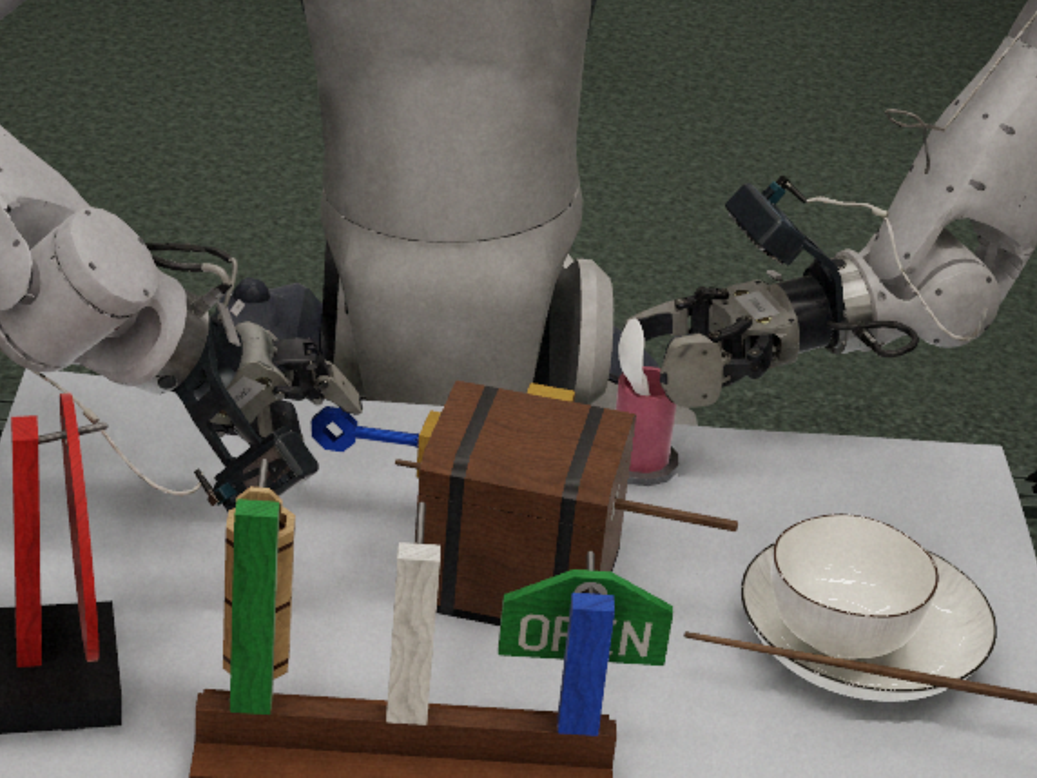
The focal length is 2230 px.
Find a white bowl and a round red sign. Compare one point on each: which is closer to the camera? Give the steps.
White bowl: at (829, 575), depth ≈ 161.4 cm
Round red sign: at (77, 488), depth ≈ 135.9 cm
Compare the depths: 135.9 < 161.4
Closer to the camera: round red sign
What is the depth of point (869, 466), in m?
1.791
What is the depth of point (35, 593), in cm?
144.3
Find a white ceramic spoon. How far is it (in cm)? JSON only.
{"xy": [640, 387], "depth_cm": 171.0}
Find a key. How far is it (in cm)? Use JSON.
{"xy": [319, 421], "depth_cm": 164.4}
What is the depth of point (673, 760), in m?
1.479
